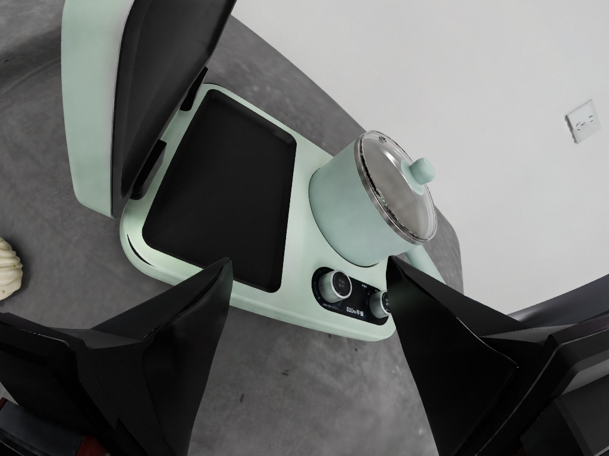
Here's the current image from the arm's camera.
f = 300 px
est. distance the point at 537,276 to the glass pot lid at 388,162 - 1.04m.
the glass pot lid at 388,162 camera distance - 0.33m.
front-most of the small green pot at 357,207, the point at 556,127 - The small green pot at 357,207.
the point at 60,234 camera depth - 0.22m.
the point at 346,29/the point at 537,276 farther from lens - The point at 537,276.
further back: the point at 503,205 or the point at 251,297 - The point at 503,205.
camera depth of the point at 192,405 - 0.07m.
